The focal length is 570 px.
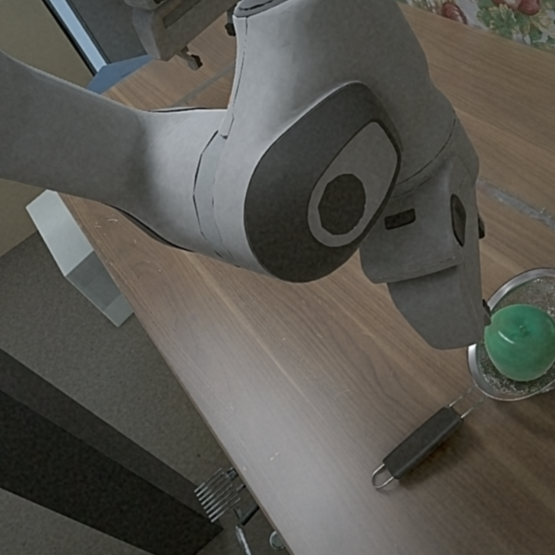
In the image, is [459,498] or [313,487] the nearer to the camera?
[459,498]

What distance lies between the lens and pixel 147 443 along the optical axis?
5.707 ft

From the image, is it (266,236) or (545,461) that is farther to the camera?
(545,461)

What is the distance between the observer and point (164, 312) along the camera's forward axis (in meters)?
0.817

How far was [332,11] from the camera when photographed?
11.17 inches

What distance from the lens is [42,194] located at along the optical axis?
2.146 meters

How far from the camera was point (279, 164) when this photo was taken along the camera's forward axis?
0.915ft

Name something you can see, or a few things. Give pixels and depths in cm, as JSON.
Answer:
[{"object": "sieve", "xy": [408, 449], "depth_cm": 57.2}, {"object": "green toy apple", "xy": [517, 336], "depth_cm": 53.6}]

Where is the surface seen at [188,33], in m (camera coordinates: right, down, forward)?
(-0.130, -0.360, 0.846)

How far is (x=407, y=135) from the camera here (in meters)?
0.337

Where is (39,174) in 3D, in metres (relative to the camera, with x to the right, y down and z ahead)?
(-0.130, -0.057, 0.317)

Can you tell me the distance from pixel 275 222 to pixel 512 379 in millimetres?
418

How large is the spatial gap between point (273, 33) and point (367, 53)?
5.1cm

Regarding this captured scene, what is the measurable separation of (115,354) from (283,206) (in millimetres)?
1827

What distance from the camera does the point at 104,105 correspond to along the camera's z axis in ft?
1.105

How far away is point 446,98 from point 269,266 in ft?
0.553

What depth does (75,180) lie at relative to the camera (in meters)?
0.333

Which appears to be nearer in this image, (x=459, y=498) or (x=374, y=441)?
(x=459, y=498)
